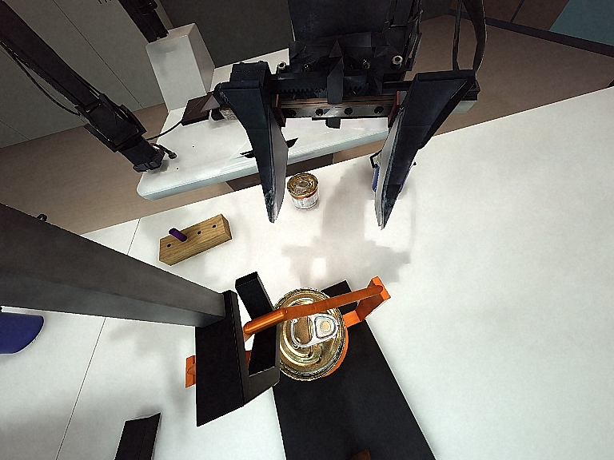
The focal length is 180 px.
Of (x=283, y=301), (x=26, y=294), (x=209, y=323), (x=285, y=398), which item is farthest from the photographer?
(x=285, y=398)

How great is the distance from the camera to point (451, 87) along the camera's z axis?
0.09 meters

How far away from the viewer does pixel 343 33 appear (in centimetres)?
10.1

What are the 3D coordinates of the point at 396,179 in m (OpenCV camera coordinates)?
(0.051, -0.029, 0.102)

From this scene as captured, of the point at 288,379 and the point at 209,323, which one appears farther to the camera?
the point at 288,379

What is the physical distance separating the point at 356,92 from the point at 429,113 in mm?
63

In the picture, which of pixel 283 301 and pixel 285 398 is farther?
pixel 285 398

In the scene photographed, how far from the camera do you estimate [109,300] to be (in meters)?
0.02

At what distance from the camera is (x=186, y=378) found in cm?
8.5

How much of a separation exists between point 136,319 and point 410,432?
0.25 m

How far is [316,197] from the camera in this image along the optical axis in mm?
319

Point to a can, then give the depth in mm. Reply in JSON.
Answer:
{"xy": [318, 374], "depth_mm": 111}

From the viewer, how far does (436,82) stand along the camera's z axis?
0.289 ft

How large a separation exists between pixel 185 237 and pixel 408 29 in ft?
1.70

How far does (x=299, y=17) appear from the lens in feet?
0.32

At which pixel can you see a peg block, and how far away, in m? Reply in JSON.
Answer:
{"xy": [175, 249], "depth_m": 0.292}

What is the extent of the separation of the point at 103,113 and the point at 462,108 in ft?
1.78

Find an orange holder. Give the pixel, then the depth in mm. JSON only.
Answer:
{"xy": [372, 303], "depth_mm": 114}

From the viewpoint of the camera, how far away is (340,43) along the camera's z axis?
10.2 centimetres

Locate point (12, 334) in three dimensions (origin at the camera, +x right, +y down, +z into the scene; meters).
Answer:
(-0.414, 0.146, 0.253)
